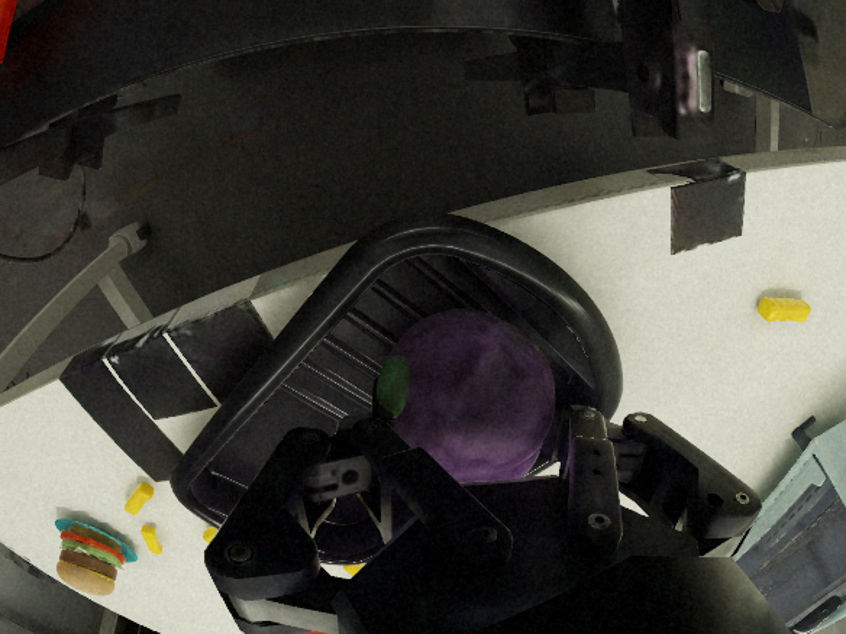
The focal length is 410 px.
Input: For the fingertips to meet the toy hamburger, what sideways, vertical and forward/back shift is required?
Output: It's 0.338 meters left, 0.221 meters down and 0.025 meters forward.
